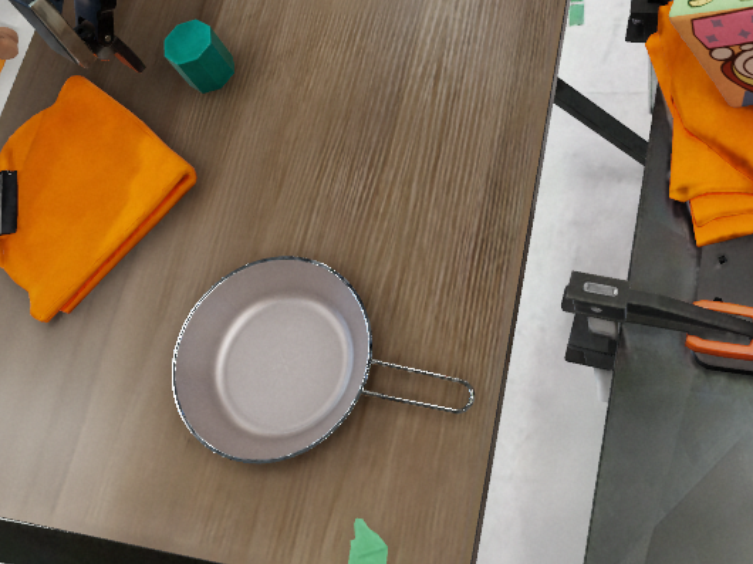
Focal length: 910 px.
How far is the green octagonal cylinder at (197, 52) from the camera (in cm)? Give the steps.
Real span ≈ 5.4 cm
Edges: (174, 27), (224, 83)
Apparent span = sqrt((224 - 174)^2 + (83 - 27)^2) = 75 px
Distance from the camera = focal length * real span / apparent span = 910 * 5.4 / 75 = 65.5 cm
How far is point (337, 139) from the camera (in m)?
0.660
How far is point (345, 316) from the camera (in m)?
0.595
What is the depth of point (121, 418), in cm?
61.3
